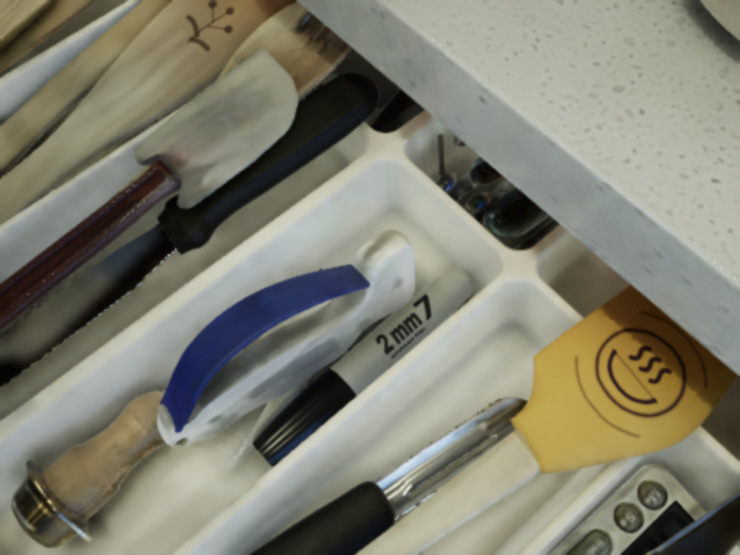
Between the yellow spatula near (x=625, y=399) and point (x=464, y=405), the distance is 8 centimeters.
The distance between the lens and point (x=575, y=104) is 22 centimeters.
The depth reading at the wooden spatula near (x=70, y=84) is 40 centimeters.
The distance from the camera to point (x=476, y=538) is 31 centimeters.
